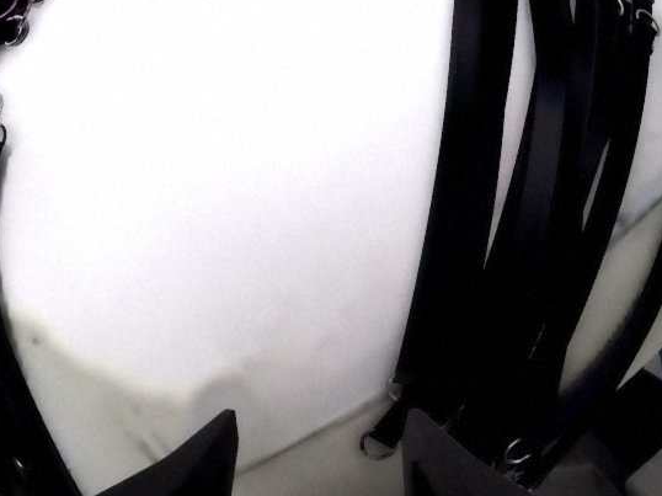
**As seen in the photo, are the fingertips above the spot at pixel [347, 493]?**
Yes.

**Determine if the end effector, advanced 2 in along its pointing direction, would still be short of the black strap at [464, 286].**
Yes.

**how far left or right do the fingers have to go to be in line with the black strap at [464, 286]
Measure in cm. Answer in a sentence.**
The side offset from the fingertips to the black strap at [464, 286] works out to 7.7 cm right.

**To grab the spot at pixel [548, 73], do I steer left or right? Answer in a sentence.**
From the hand's current position, the spot at pixel [548, 73] is to the right.

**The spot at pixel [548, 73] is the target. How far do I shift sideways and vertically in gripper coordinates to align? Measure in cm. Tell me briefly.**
Move the gripper 12.0 cm right and 12.0 cm up.

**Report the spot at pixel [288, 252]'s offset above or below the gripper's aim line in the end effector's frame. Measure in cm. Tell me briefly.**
It's 1.2 cm up.

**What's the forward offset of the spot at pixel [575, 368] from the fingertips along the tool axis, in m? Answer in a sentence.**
Only counting the approach direction, the spot at pixel [575, 368] is forward of the fingertip plane by 0.099 m.

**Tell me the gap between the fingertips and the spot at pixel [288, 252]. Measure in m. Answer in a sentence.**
The straight-line distance between the gripper tips and the spot at pixel [288, 252] is 0.119 m.

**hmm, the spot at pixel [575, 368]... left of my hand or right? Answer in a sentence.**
To reach the spot at pixel [575, 368], the hand has to go right.

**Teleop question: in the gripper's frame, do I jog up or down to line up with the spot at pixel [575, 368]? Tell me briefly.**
Move the gripper down.

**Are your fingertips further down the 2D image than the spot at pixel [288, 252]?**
Yes.

